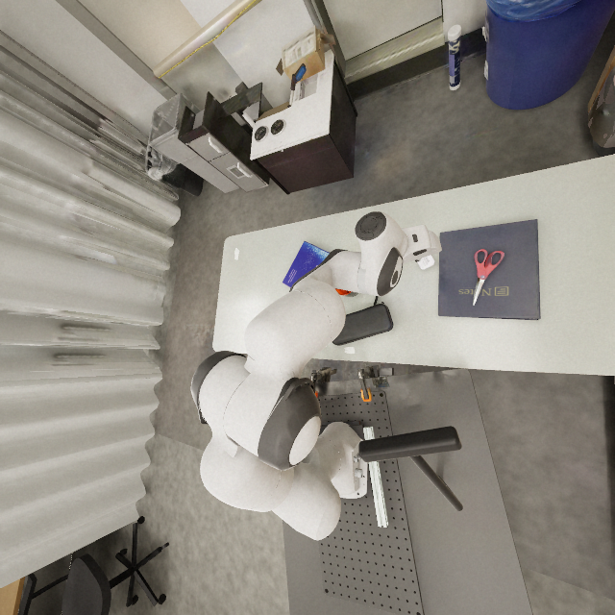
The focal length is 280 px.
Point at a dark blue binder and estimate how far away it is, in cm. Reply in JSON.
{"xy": [456, 282], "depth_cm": 88.8}
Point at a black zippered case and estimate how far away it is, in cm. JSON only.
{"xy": [376, 316], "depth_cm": 95.1}
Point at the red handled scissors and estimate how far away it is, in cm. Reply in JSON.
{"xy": [490, 268], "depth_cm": 83.3}
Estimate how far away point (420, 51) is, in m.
1.713
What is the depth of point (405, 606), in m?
0.768
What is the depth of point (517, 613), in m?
0.666
